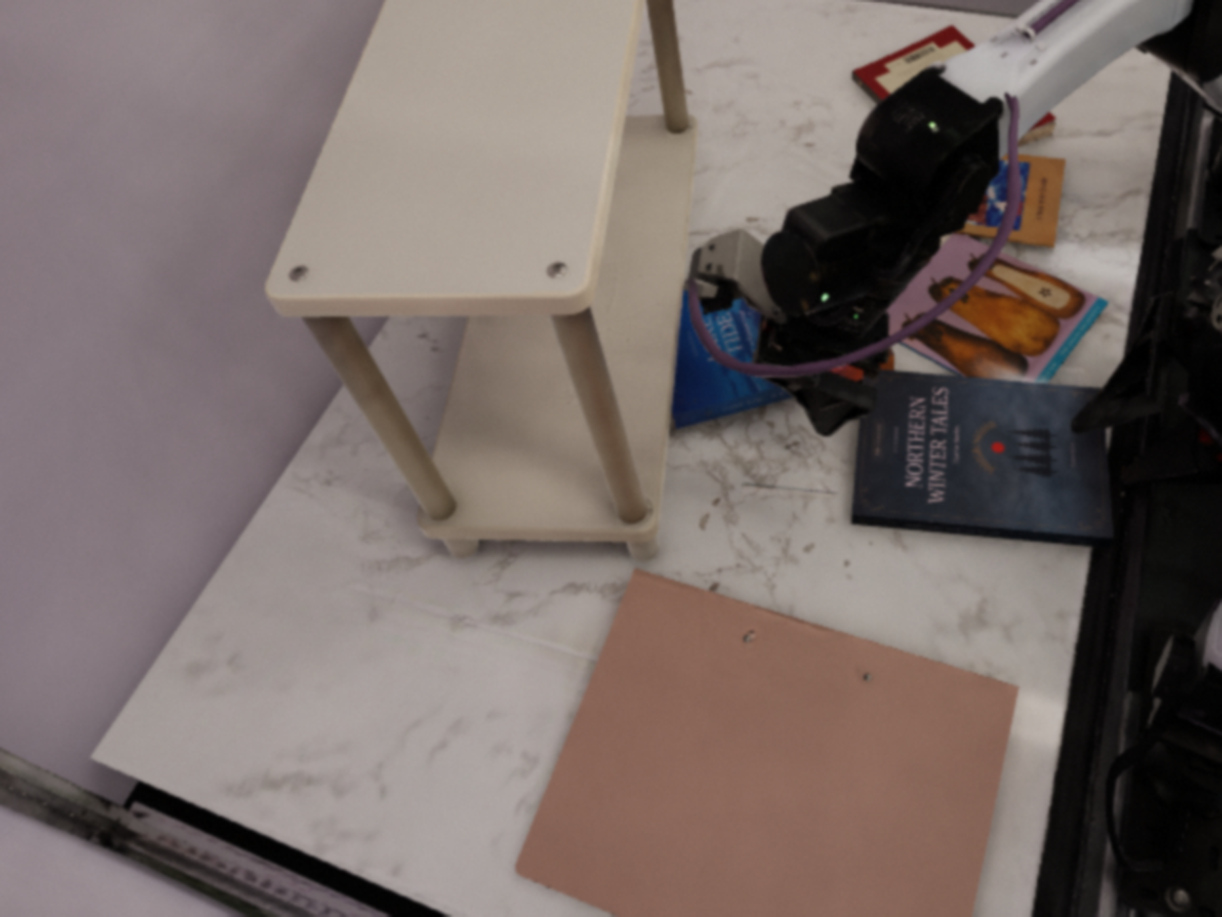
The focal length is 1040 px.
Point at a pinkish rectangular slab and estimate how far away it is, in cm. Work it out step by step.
Location: (673, 719)
Edges: (572, 725), (985, 852)
Size in pixels = √((985 - 572)² + (852 - 725)²) = 432 px
Actual size ≈ 30.6 cm
Depth = focal length × actual size / size in pixels = 1040 × 30.6 / 432 = 73.7 cm
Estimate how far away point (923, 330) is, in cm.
98.6
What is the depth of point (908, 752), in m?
0.744
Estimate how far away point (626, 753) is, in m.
0.769
